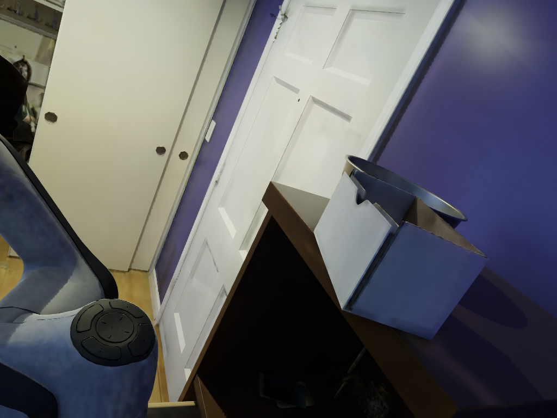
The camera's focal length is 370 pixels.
Give your best guess for how wide the open box at (398,283) is. Report lengths in centimetres. Digits only.

15.6

How long is the dark blue flat rectangle at (282,385) please? Report lengths in centimetres. Digits only.

8.4

Tell me which of the open box at (398,283) and the dark blue flat rectangle at (282,385) sits nearer to the lens.

open box

Now find how far the open box at (398,283) is from the dark blue flat rectangle at (282,385). Report lengths in centimetres. Digits only.

51.3

